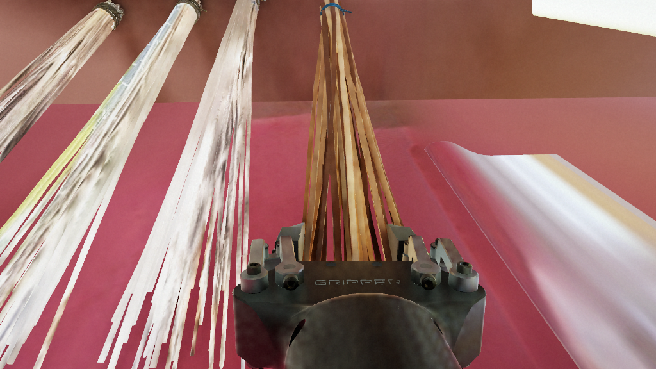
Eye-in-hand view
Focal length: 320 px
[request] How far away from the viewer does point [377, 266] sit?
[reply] about 13.6 cm
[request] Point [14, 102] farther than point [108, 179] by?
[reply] about 5.2 cm
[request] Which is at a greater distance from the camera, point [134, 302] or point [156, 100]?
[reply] point [156, 100]
